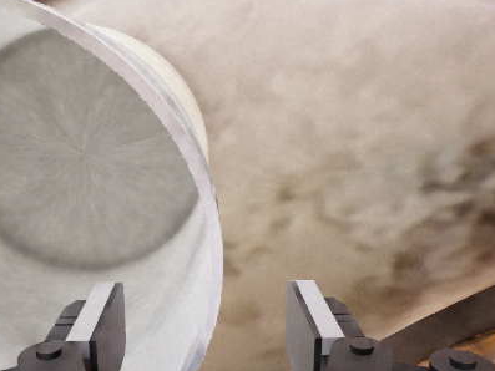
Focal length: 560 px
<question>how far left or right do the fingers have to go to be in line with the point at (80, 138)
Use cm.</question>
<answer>I need to move sideways to line up with the point at (80, 138), and the move is 8.3 cm left.</answer>
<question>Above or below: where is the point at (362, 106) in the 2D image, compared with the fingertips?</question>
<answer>The point at (362, 106) appears above the fingertips in the 2D image.</answer>
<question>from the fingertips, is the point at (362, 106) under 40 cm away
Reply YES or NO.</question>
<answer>YES</answer>
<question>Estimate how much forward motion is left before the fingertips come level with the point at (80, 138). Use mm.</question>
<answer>Along the gripper's pointing direction, the point at (80, 138) lies ahead of the fingertips by 238 mm.</answer>
